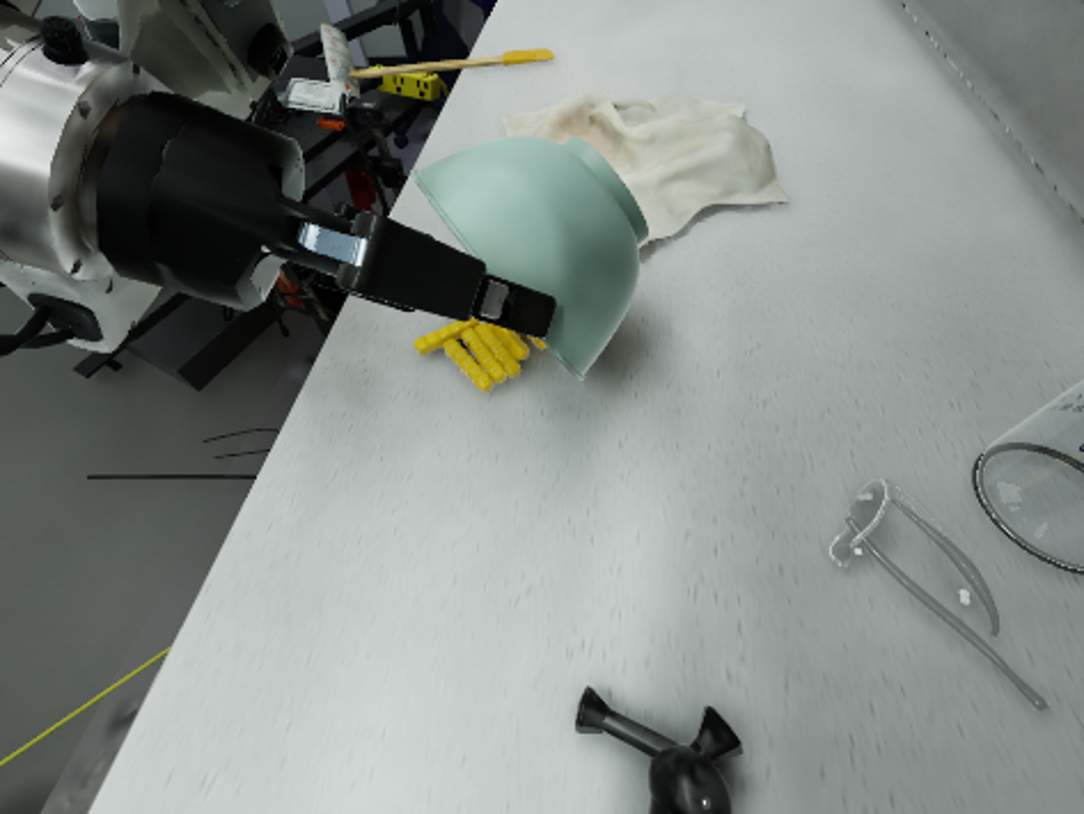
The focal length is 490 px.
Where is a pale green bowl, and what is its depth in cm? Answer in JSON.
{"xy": [519, 218], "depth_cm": 24.2}
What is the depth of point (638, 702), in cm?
23.7
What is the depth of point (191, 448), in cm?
134.6
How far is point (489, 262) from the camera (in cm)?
23.7
